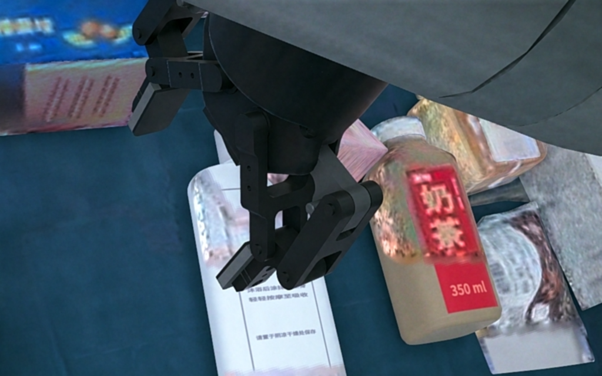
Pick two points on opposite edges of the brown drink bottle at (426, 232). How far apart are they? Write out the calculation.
Actual size ≈ 14.4 cm
Endpoints: (400, 136), (455, 337)
Size in pixels = √((455 - 400)² + (337 - 136)²) = 208 px
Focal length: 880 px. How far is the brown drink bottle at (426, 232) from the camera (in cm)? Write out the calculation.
Depth = focal length × actual size / size in pixels = 880 × 14.4 / 208 = 60.9 cm
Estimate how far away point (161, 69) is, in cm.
40.8
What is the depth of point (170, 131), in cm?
60.4
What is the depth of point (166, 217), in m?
0.576
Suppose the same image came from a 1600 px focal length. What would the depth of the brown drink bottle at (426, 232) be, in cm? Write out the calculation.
Depth = focal length × actual size / size in pixels = 1600 × 14.4 / 208 = 110.8 cm
